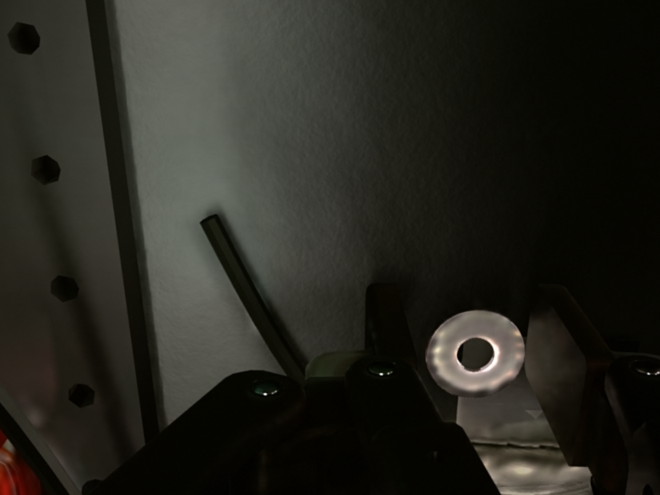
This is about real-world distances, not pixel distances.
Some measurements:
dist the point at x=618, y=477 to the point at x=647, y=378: 18 mm
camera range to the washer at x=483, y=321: 179 mm
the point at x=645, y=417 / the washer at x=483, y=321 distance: 67 mm
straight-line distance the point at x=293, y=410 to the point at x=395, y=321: 38 mm
